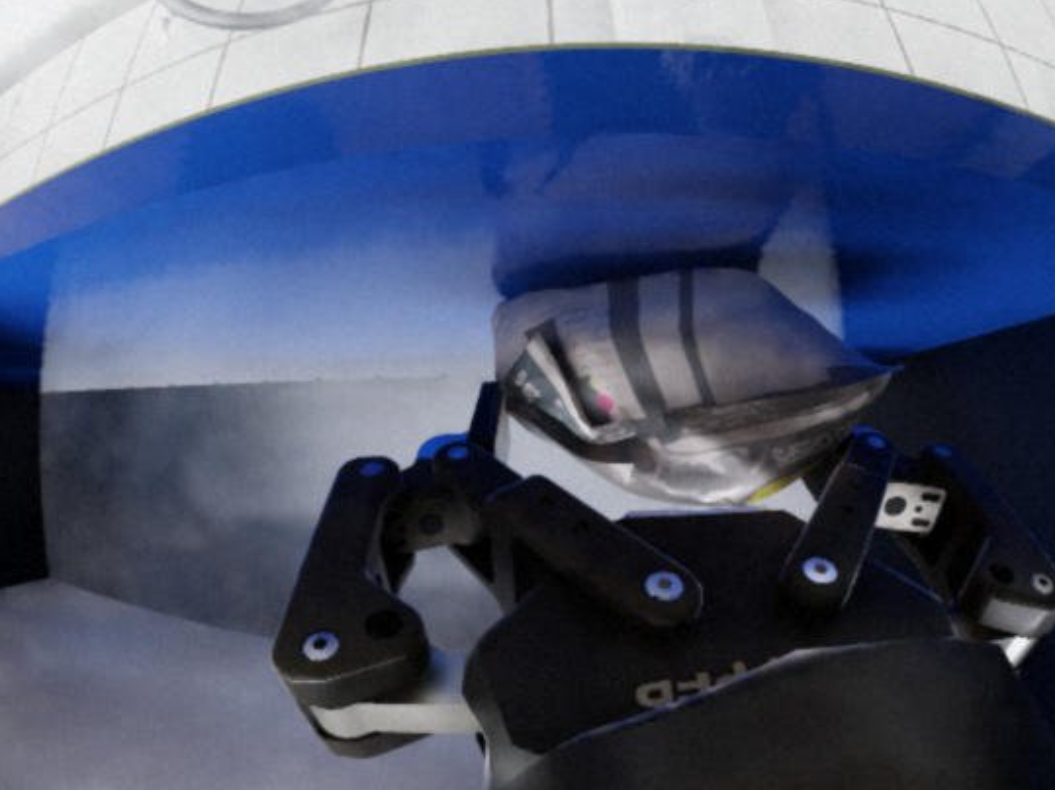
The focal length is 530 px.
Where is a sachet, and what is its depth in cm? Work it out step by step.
Location: (597, 384)
Edges: (608, 480), (742, 269)
Apparent span = sqrt((742 - 608)^2 + (480 - 269)^2) = 250 px
Real span: about 6.7 cm
Depth = focal length * real span / apparent span = 530 * 6.7 / 250 = 14.2 cm
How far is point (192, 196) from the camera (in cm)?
8.3
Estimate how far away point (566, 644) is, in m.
0.071
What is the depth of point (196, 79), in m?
0.493
